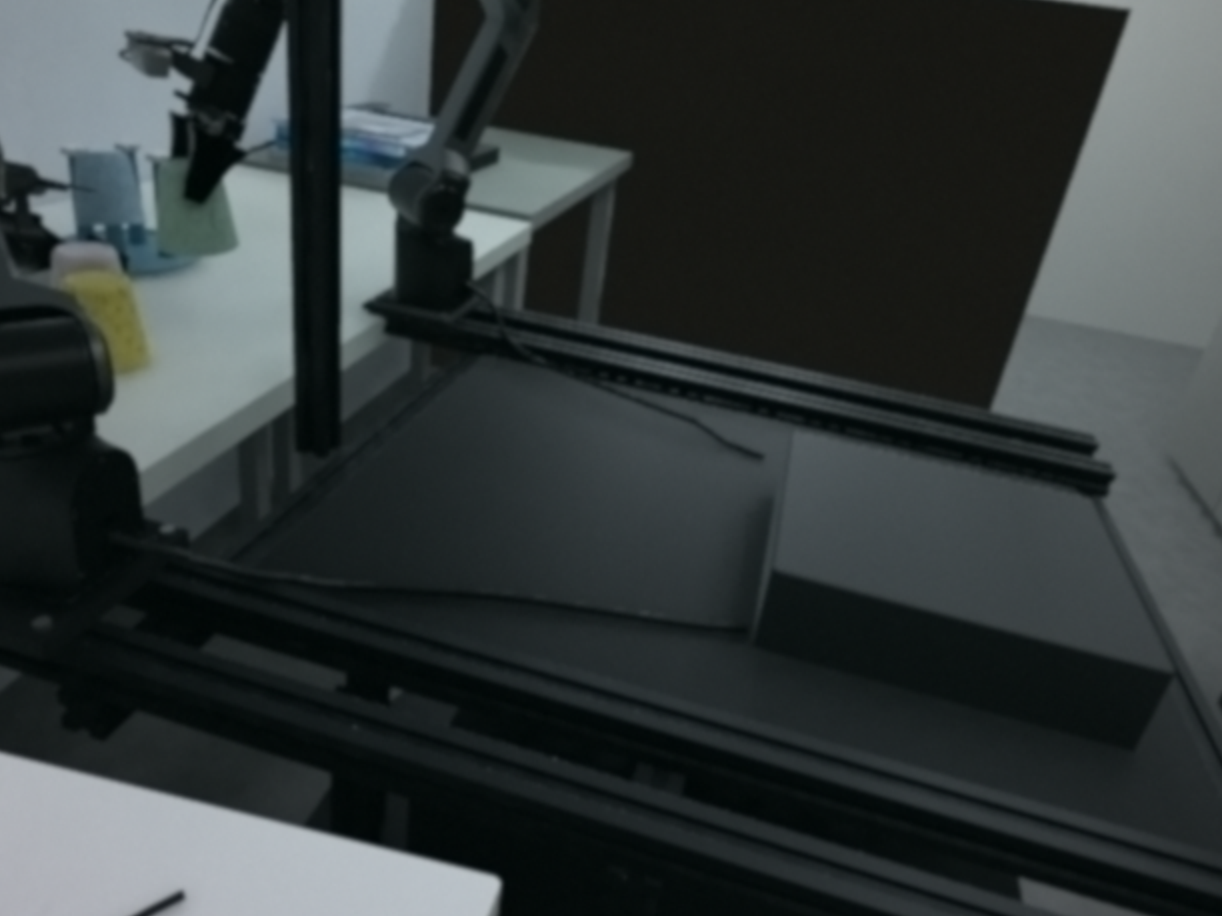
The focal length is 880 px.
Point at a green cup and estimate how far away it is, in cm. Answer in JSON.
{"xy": [195, 235], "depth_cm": 88.2}
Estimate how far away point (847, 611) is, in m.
0.598
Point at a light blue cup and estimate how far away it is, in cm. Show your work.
Location: (117, 175)
Opposite edges: (112, 152), (112, 224)
Apparent size = 224 - 152 = 72 px
Actual size ≈ 8.3 cm
Depth = focal length * actual size / apparent size = 880 * 8.3 / 72 = 101.4 cm
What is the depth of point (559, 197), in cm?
171.2
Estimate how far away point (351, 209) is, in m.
1.488
